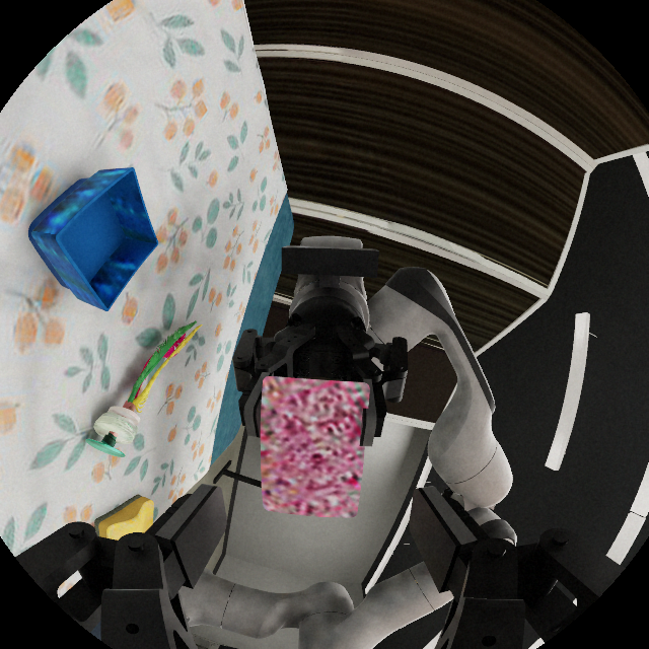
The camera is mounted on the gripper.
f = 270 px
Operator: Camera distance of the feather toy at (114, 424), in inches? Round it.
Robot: about 7 inches
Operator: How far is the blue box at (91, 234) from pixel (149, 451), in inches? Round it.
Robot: about 11 inches
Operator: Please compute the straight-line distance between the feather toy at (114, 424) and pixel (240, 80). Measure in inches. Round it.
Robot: about 16 inches
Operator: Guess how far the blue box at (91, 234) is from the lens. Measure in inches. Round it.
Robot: about 5 inches
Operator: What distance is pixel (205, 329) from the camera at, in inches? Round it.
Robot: about 15 inches
